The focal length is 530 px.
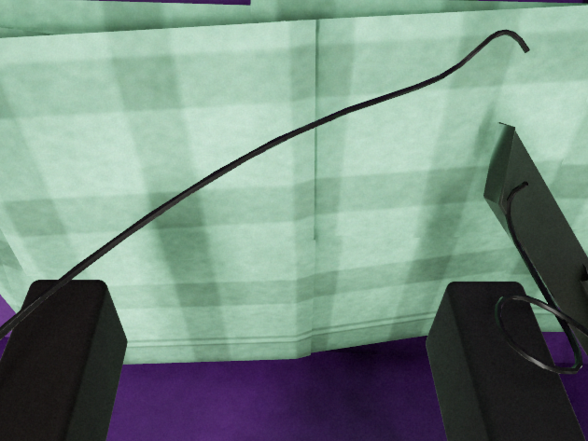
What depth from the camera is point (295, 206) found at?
151 mm

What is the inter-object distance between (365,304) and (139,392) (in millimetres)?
116

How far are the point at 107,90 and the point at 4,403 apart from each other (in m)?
0.070

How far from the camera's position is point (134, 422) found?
23.2 centimetres

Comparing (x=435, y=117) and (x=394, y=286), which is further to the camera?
(x=394, y=286)

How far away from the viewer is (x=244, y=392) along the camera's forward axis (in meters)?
0.247

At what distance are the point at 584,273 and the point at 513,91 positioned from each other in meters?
0.051

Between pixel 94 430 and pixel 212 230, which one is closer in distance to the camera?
pixel 94 430

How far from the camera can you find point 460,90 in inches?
5.37

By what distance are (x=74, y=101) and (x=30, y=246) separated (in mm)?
55

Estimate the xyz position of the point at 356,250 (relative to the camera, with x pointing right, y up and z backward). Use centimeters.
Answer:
(2.0, -1.0, -17.2)

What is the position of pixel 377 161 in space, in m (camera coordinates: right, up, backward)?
(0.023, 0.017, -0.149)

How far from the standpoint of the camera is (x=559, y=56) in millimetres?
134

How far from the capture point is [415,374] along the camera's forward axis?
0.262m

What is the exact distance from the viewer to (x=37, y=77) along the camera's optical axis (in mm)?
118

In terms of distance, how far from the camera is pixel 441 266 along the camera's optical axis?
0.188 metres

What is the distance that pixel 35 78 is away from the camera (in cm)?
11.8

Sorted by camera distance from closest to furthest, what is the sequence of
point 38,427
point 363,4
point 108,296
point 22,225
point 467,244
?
point 38,427 < point 108,296 < point 363,4 < point 22,225 < point 467,244

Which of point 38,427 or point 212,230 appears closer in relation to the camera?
point 38,427

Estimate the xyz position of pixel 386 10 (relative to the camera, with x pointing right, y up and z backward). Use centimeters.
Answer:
(2.2, 5.0, -12.6)

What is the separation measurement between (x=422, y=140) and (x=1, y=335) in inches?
4.48

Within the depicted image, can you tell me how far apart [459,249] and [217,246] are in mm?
82

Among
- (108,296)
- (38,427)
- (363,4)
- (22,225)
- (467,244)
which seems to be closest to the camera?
(38,427)
